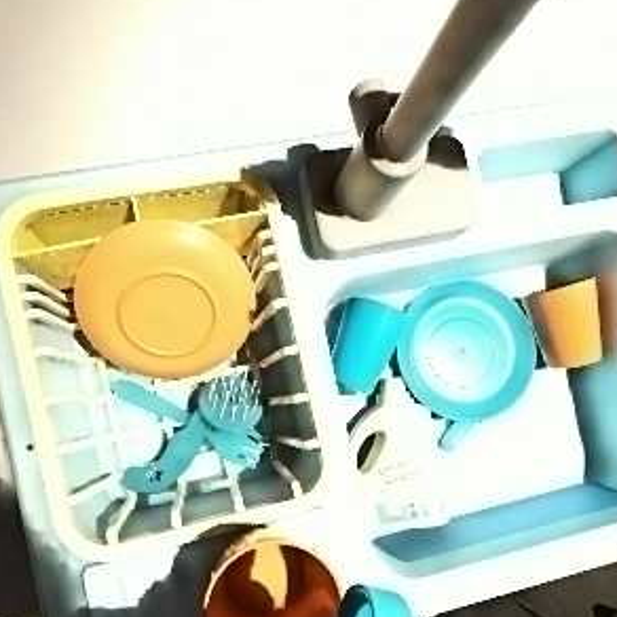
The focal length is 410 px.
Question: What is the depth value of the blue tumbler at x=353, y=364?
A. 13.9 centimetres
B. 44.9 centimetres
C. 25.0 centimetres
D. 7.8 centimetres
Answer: C.

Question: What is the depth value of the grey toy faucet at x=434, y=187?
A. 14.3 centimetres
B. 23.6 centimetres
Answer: B.

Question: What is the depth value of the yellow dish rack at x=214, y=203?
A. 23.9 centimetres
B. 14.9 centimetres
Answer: A.

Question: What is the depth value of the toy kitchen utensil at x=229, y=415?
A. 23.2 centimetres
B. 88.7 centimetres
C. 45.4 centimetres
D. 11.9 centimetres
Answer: A.

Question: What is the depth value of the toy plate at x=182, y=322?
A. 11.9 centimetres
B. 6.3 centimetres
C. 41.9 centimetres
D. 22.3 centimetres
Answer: D.

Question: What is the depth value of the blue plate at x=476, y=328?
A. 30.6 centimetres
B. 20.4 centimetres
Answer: A.

